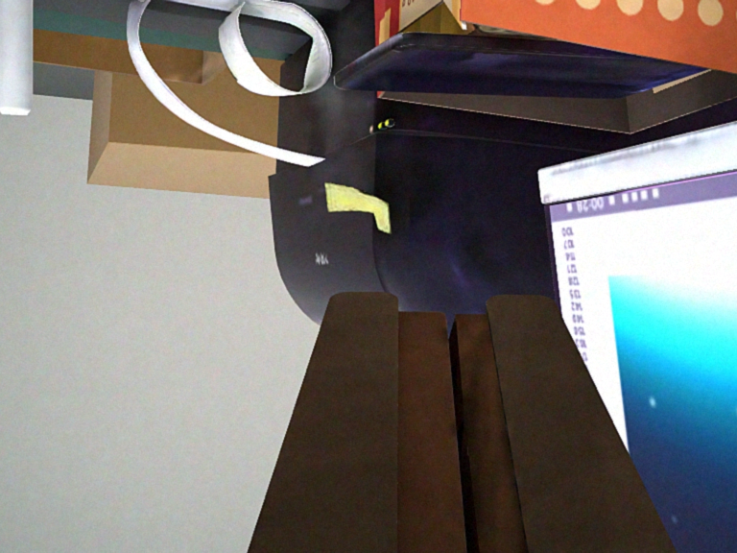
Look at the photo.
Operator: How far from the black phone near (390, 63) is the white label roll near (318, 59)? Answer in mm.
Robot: 215mm
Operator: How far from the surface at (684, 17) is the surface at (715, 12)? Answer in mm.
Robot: 15mm
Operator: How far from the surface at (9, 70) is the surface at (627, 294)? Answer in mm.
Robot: 237mm
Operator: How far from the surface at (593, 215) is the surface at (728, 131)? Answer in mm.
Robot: 88mm
